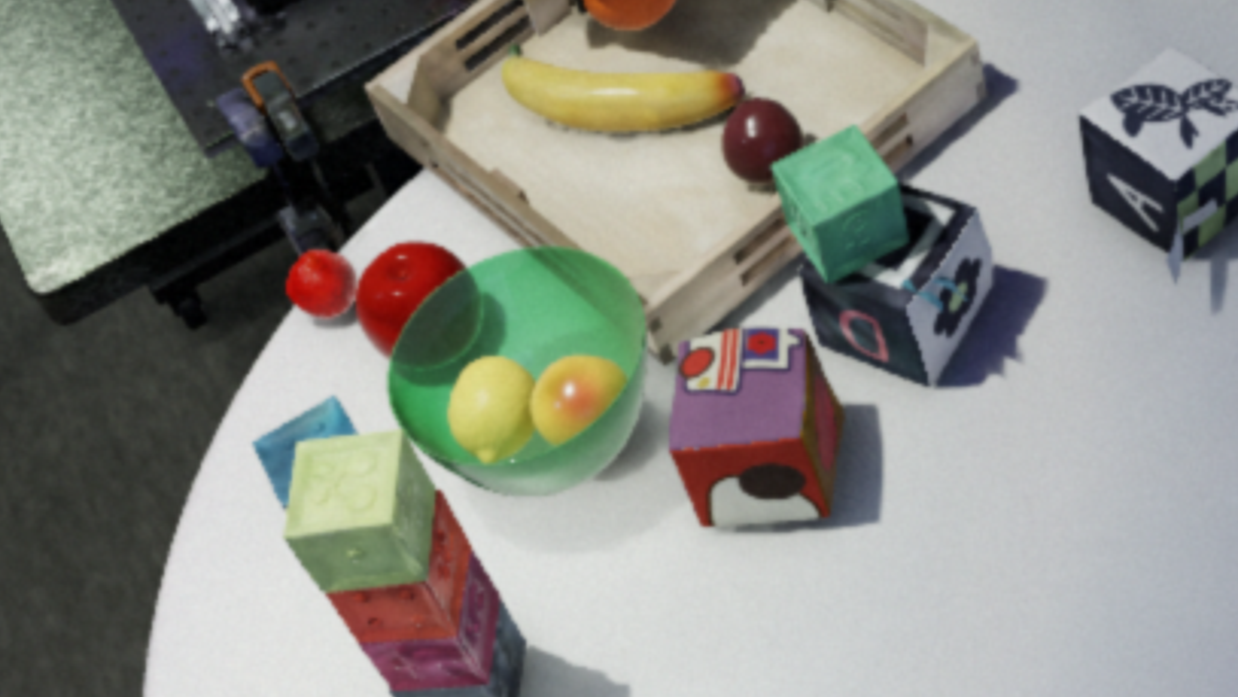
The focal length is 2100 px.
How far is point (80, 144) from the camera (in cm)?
154.5
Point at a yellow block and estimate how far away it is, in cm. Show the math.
Pixel: (336, 537)
Edge pixels: (350, 435), (367, 586)
Span in the image = sqrt((367 - 350)^2 + (586 - 435)^2) = 152 px
True span ≈ 7.4 cm
Distance from the camera = focal length * true span / span in the image = 2100 * 7.4 / 152 = 102.2 cm
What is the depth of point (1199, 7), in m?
1.366
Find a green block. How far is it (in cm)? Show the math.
Pixel: (841, 235)
Edge pixels: (812, 143), (871, 261)
Span in the image = sqrt((871 - 812)^2 + (261 - 143)^2) = 132 px
True span ≈ 7.4 cm
Distance from the camera = focal length * true span / span in the image = 2100 * 7.4 / 132 = 117.7 cm
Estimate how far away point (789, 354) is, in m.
1.149
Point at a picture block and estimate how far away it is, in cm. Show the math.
Pixel: (725, 403)
Edge pixels: (757, 325), (757, 523)
Span in the image = 523 - 325 = 198 px
True span ≈ 11.1 cm
Distance from the camera = focal length * true span / span in the image = 2100 * 11.1 / 198 = 117.7 cm
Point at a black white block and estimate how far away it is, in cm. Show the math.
Pixel: (914, 281)
Edge pixels: (851, 356), (941, 195)
Span in the image = sqrt((941 - 851)^2 + (356 - 195)^2) = 184 px
True span ≈ 11.0 cm
Distance from the camera = focal length * true span / span in the image = 2100 * 11.0 / 184 = 125.5 cm
